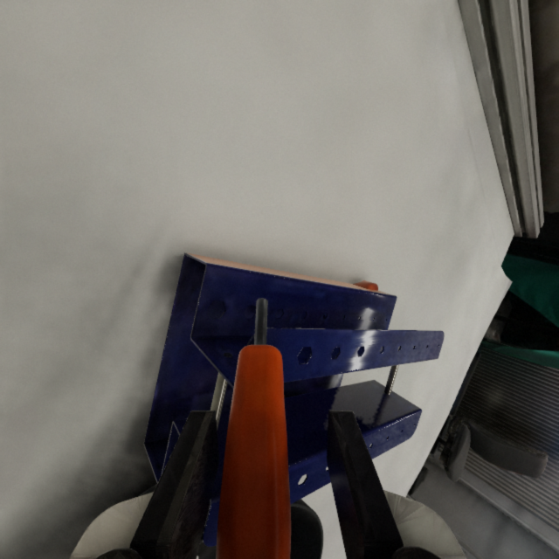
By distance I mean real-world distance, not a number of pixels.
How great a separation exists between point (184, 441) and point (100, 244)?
105mm

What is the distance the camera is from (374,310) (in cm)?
23.6

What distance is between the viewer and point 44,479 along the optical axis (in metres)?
0.143

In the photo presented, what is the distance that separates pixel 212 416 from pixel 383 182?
0.808 feet

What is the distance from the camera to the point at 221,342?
14.1 cm

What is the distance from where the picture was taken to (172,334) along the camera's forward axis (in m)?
0.165

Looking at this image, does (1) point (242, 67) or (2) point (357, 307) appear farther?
(2) point (357, 307)

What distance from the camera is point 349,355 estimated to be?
0.143 m

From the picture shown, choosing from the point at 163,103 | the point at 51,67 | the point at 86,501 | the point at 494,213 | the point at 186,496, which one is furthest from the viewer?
the point at 494,213

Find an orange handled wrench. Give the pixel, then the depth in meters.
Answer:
(257, 462), 0.071 meters

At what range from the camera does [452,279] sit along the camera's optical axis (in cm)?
41.5

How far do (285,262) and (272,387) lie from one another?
0.134m

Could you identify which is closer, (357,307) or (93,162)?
(93,162)

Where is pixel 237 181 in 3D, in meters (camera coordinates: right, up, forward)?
(-0.026, 0.060, 0.169)

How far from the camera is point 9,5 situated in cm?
10.0

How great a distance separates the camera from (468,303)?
0.484 m

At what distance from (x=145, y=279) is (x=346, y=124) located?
0.598 ft

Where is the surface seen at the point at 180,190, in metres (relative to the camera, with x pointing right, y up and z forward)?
(-0.054, 0.048, 0.151)
